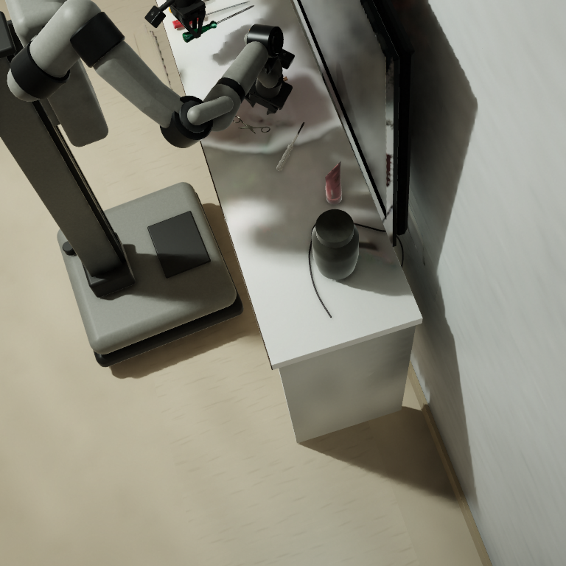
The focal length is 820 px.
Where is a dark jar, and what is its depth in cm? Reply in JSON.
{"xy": [340, 250], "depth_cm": 176.2}
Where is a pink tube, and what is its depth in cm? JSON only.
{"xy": [334, 178], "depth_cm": 189.5}
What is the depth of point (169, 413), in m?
2.56
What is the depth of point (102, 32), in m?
1.47
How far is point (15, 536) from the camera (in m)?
2.43
